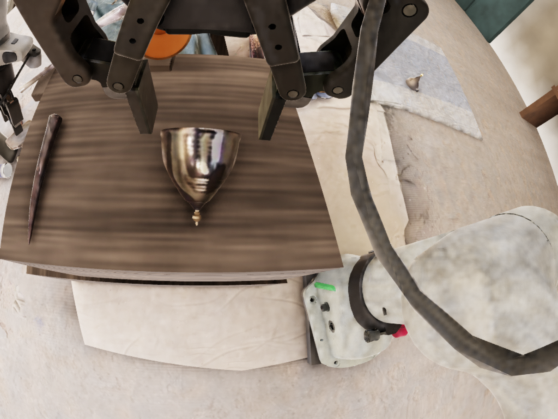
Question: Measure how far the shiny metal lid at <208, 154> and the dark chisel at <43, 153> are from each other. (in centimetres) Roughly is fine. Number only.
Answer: 14

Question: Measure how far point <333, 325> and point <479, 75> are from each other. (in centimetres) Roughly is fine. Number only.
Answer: 155

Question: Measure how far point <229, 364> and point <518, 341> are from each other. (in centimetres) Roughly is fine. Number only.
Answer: 45

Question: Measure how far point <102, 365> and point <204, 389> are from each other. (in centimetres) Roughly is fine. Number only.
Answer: 20

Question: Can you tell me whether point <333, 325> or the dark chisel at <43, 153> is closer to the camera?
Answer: dark chisel at <43, 153>

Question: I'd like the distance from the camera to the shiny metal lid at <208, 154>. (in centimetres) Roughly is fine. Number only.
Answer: 14

